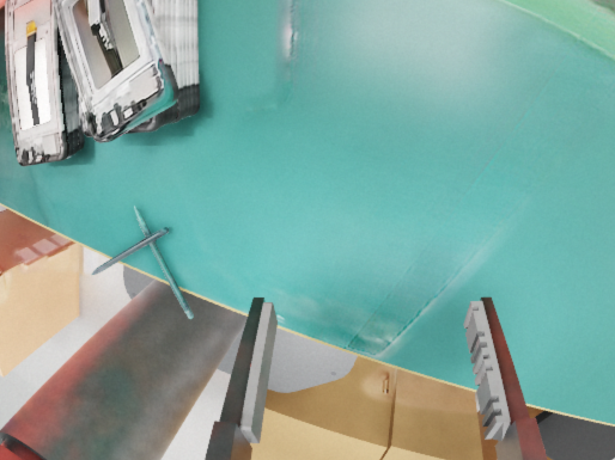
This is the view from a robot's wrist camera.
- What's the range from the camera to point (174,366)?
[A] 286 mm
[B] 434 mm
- [B] 434 mm
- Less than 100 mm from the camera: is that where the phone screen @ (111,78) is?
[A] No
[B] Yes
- [A] No
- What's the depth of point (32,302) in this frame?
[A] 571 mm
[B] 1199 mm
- [B] 1199 mm
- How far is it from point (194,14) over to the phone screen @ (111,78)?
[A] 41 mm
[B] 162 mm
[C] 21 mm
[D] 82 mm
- [D] 82 mm
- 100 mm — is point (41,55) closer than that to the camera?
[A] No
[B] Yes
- [A] No
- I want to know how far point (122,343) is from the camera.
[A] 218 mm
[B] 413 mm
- [B] 413 mm
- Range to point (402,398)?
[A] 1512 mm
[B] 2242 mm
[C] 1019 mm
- [C] 1019 mm
